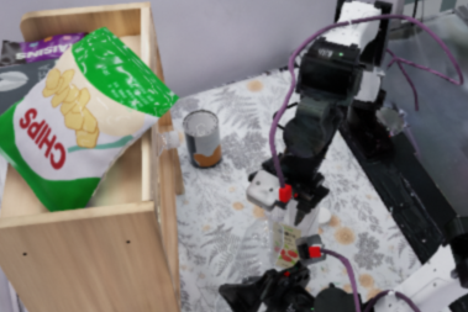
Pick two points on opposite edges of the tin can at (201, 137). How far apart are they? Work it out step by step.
Real size: about 13.2 cm
Endpoints: (199, 109), (205, 170)
Size in pixels = sqrt((205 - 199)^2 + (170 - 109)^2) = 61 px
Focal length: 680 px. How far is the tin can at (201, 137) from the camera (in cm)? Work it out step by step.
Depth = focal length * real size / size in pixels = 680 * 13.2 / 61 = 147.1 cm
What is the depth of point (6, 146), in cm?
86.2
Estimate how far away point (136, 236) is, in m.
0.83
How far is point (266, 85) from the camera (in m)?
1.62
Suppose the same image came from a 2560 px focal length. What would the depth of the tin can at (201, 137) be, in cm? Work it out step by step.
Depth = focal length * real size / size in pixels = 2560 * 13.2 / 61 = 554.0 cm
